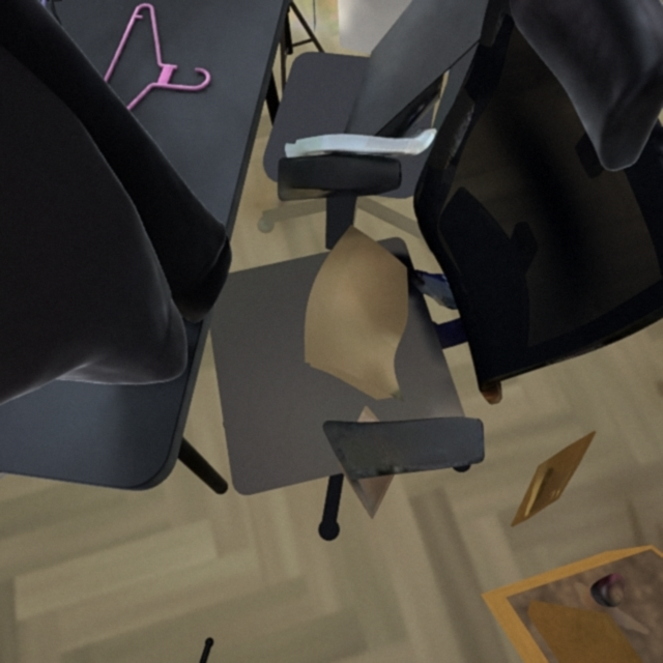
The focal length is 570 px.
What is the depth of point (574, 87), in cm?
60.9
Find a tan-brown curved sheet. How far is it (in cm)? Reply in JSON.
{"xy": [369, 318], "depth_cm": 101.6}
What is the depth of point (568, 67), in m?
0.610
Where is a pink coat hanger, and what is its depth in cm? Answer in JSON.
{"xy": [169, 68], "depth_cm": 106.6}
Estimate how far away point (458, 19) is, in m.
1.006
